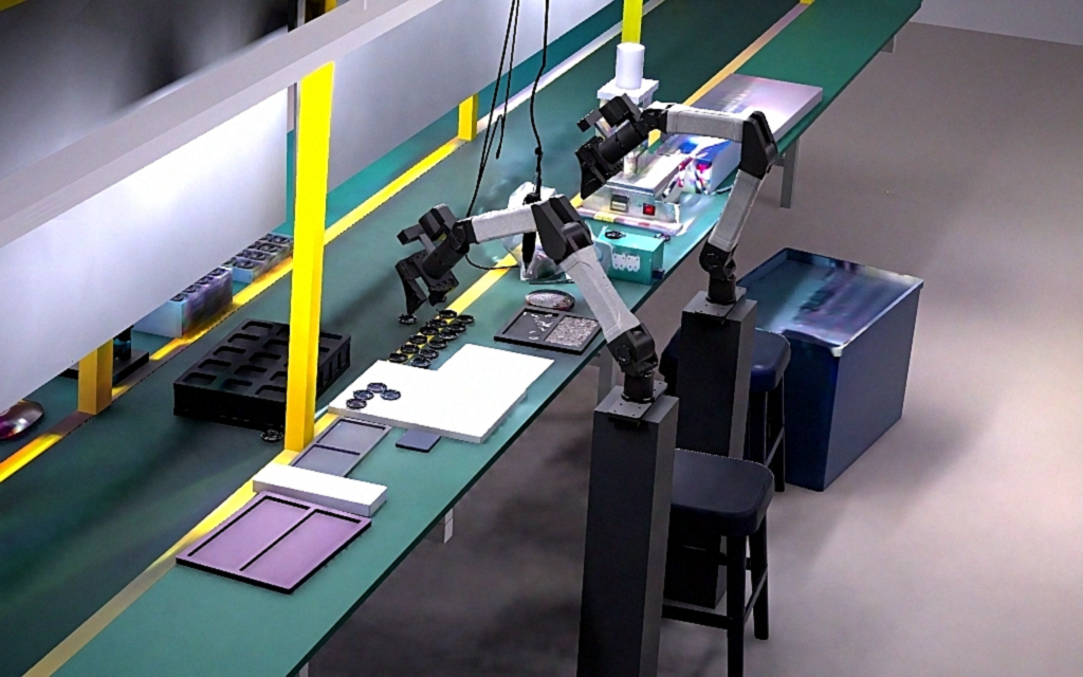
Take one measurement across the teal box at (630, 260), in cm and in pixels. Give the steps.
Actual span ~ 11.9 cm
Edge pixels: (627, 281), (635, 234)
Span in the image = sqrt((635 - 627)**2 + (281 - 234)**2) = 48 px
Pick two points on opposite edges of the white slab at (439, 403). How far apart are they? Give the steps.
Actual span ~ 33.9 cm
Edge pixels: (350, 386), (505, 417)
Span in the image = sqrt((505 - 350)**2 + (417 - 386)**2) = 158 px
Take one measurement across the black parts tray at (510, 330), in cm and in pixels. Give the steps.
Actual span ~ 20.4 cm
Edge pixels: (506, 322), (595, 337)
Span in the image = sqrt((595 - 506)**2 + (337 - 322)**2) = 90 px
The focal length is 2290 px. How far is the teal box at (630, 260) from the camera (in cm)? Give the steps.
Depth = focal length * actual span / span in the image = 2290 * 11.9 / 48 = 567.7 cm
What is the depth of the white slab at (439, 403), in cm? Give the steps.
Depth = focal length * actual span / span in the image = 2290 * 33.9 / 158 = 491.3 cm
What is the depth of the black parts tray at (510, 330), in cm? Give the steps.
Depth = focal length * actual span / span in the image = 2290 * 20.4 / 90 = 519.1 cm
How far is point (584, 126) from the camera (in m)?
5.20
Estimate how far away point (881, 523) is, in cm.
595.7
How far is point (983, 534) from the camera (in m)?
5.92
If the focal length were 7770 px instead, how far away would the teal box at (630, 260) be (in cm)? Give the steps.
Depth = focal length * actual span / span in the image = 7770 * 11.9 / 48 = 1926.3 cm
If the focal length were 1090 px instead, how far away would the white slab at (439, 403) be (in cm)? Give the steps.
Depth = focal length * actual span / span in the image = 1090 * 33.9 / 158 = 233.9 cm
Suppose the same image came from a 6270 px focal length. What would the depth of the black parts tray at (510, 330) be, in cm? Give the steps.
Depth = focal length * actual span / span in the image = 6270 * 20.4 / 90 = 1421.2 cm
